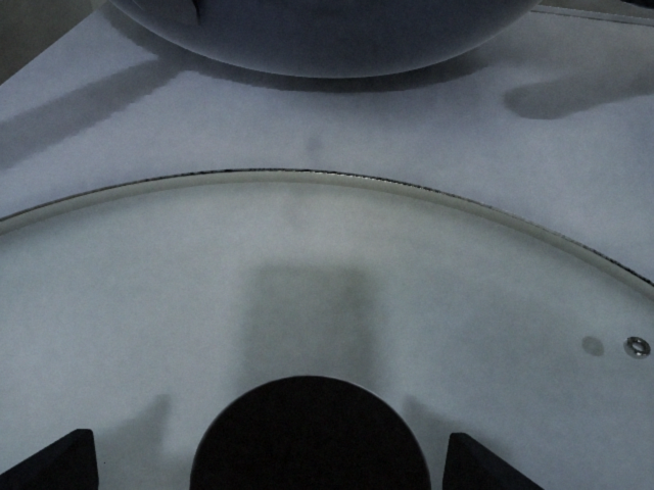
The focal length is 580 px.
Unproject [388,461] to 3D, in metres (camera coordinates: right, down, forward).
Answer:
(0.009, 0.033, 0.089)

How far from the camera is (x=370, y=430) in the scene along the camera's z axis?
92 mm

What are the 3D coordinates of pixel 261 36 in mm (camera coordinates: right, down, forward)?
(-29, -92, 255)

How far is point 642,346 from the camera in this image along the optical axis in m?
0.166

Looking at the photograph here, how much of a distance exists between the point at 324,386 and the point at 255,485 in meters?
0.020

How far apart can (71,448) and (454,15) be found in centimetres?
22.9

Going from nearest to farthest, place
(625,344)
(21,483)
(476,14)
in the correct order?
1. (21,483)
2. (625,344)
3. (476,14)

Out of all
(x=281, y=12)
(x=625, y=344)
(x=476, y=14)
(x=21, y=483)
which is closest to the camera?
(x=21, y=483)

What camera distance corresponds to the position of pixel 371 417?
0.095 meters

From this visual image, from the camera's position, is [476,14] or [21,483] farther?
[476,14]

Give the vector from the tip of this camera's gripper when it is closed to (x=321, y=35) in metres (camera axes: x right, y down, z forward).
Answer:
(0.008, -0.131, 0.140)

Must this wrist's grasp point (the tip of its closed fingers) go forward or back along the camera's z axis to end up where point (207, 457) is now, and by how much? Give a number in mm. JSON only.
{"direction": "back", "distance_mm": 23}

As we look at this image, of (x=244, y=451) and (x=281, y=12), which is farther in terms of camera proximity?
(x=281, y=12)

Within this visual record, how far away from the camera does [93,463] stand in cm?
10.7

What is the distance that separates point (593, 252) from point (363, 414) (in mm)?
158

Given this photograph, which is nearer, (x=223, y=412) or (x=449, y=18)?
(x=223, y=412)

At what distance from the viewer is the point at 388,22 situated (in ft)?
0.809

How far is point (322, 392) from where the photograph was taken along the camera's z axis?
0.097 meters

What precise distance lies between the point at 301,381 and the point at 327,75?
0.225 meters

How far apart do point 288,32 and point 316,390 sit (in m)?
0.192

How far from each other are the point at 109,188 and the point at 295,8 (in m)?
0.103

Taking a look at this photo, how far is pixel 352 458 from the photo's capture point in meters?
0.088

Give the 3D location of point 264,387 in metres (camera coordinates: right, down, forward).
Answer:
(-0.011, 0.024, 0.098)

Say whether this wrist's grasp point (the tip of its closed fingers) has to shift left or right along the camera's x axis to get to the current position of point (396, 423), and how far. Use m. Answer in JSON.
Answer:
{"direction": "right", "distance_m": 0.021}

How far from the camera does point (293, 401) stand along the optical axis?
0.313ft

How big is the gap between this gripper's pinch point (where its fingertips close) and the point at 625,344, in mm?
110

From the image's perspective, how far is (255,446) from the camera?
89 mm
